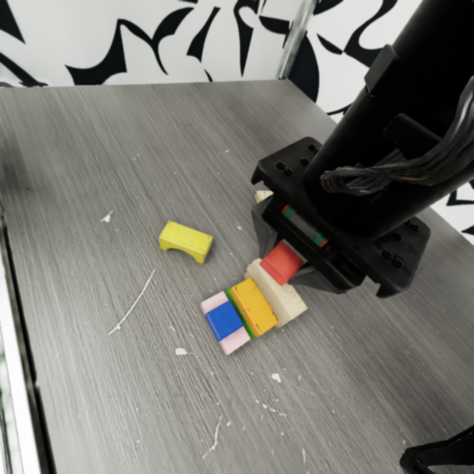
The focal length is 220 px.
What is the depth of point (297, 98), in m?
0.618
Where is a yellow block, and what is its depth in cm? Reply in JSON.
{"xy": [192, 242], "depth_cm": 26.3}
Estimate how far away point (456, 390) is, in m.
0.275
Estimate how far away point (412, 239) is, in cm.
12.6
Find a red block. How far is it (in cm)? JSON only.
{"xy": [284, 269], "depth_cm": 19.8}
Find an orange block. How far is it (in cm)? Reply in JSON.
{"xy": [257, 306], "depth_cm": 24.0}
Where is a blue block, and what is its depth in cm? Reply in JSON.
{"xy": [225, 326], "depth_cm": 22.0}
